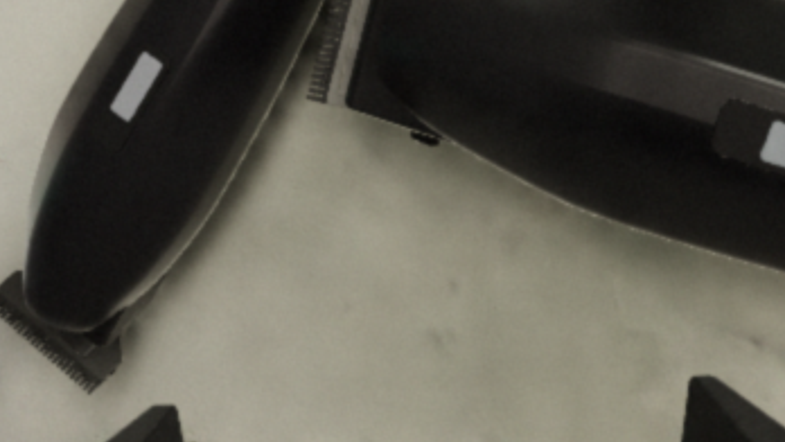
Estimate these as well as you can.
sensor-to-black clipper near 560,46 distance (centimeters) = 14.4
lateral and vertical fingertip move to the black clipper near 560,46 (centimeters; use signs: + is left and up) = [-2.2, +3.2]
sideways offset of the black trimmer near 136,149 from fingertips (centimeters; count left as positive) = +6.5
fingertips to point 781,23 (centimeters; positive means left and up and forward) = [-5.8, +3.7, +5.3]
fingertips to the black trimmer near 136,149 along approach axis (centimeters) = 8.3
